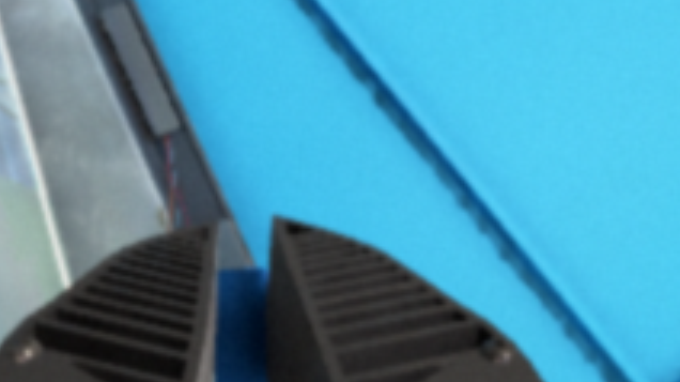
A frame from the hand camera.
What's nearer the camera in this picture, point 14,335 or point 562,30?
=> Point 14,335 is nearer.
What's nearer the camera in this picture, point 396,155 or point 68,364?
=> Point 68,364 is nearer.
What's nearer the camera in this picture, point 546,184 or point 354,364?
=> Point 354,364 is nearer.
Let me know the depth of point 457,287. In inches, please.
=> About 7.8 inches.
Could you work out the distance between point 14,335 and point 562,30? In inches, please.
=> Somewhere around 6.6 inches.
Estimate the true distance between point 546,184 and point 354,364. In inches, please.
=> I get 4.9 inches.
